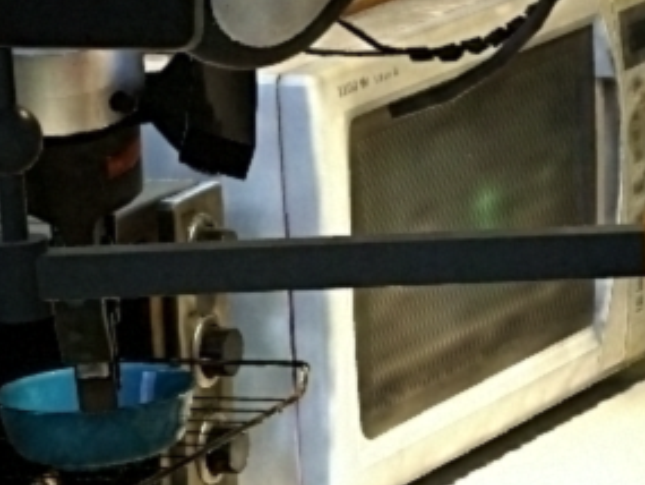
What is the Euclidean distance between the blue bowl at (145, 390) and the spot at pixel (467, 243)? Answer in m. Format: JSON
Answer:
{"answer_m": 0.77}
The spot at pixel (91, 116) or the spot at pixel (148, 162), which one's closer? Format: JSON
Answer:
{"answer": "spot at pixel (91, 116)"}
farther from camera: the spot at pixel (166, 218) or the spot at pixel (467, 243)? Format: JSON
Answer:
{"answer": "spot at pixel (166, 218)"}
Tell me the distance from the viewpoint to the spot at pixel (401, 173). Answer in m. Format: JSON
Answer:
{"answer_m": 3.27}
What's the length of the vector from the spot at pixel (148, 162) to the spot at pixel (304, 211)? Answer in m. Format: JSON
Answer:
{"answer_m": 0.11}
